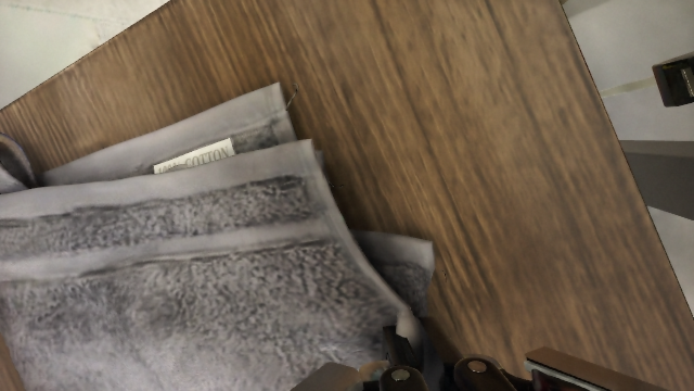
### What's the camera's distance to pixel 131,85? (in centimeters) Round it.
Roughly 18 cm from the viewpoint.

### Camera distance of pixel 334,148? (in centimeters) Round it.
Around 17 cm.

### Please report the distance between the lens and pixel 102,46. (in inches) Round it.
7 in from the camera.

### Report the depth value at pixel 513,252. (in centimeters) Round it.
The depth is 16 cm.

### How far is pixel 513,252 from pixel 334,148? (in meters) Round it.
Looks like 0.08 m.

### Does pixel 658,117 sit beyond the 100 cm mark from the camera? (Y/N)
N.

